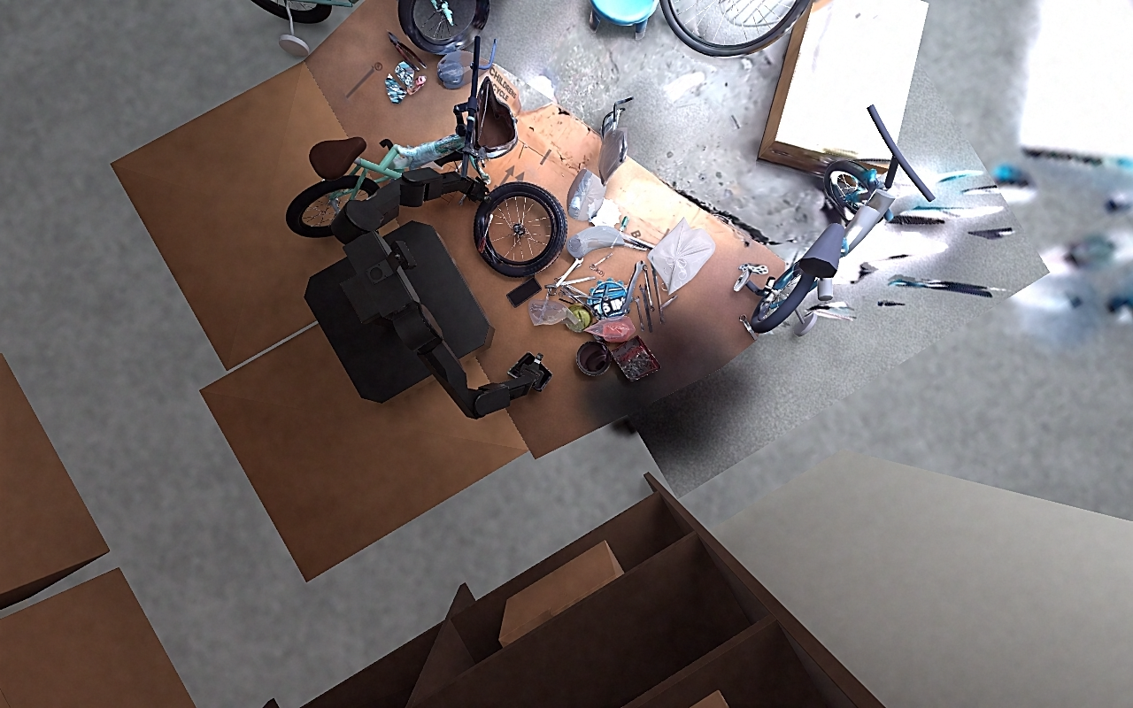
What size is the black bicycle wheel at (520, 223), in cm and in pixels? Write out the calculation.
True size ~ 43.4 cm
Edges: (520, 180), (520, 277)
Size in pixels = 277 - 180 = 97 px
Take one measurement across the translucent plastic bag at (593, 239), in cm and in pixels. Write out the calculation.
True size ~ 26.2 cm
Edges: (566, 248), (619, 232)
Size in pixels = sqrt((619 - 566)**2 + (248 - 232)**2) = 55 px
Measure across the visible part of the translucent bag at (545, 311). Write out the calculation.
True size ~ 20.2 cm
Edges: (528, 312), (571, 311)
Size in pixels = sqrt((571 - 528)**2 + (312 - 311)**2) = 43 px
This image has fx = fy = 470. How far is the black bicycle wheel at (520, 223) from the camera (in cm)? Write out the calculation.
Distance = focal length * true size / size in pixels = 470 * 43.4 / 97 = 210.3 cm
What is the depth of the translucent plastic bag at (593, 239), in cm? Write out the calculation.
Distance = focal length * true size / size in pixels = 470 * 26.2 / 55 = 223.9 cm
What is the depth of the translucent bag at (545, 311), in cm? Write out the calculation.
Distance = focal length * true size / size in pixels = 470 * 20.2 / 43 = 220.8 cm
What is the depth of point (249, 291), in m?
2.21
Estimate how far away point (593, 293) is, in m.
2.25
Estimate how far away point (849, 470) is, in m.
2.04
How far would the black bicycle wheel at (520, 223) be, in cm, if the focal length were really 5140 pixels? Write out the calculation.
Distance = focal length * true size / size in pixels = 5140 * 43.4 / 97 = 2299.8 cm
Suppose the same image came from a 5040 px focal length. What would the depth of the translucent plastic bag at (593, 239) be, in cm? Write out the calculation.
Distance = focal length * true size / size in pixels = 5040 * 26.2 / 55 = 2400.9 cm
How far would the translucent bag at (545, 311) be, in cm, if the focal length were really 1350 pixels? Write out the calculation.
Distance = focal length * true size / size in pixels = 1350 * 20.2 / 43 = 634.2 cm
